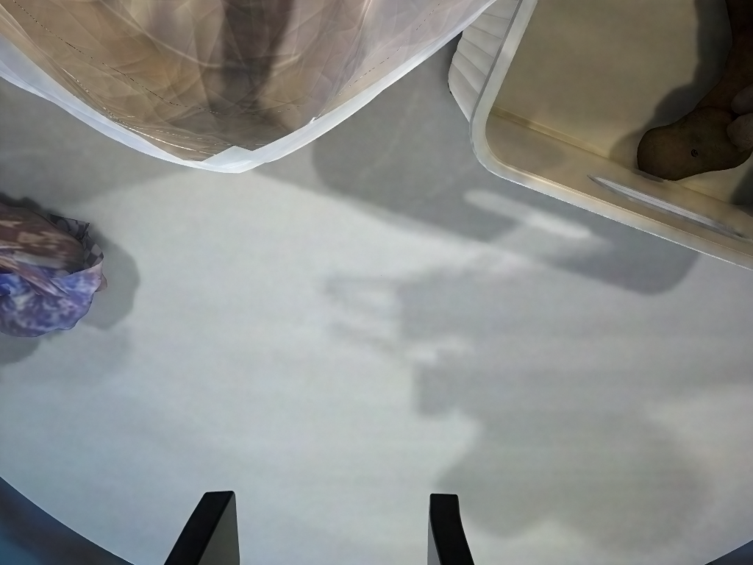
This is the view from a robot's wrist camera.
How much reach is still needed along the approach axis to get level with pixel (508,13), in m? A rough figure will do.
0.18 meters
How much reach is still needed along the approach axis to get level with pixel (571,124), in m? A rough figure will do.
0.32 meters
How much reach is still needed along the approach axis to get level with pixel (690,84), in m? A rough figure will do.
0.32 meters
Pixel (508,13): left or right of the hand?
right
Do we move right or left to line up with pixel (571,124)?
right
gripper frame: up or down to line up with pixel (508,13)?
up
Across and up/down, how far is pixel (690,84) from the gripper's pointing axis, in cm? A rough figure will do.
right by 24 centimeters, then up by 14 centimeters
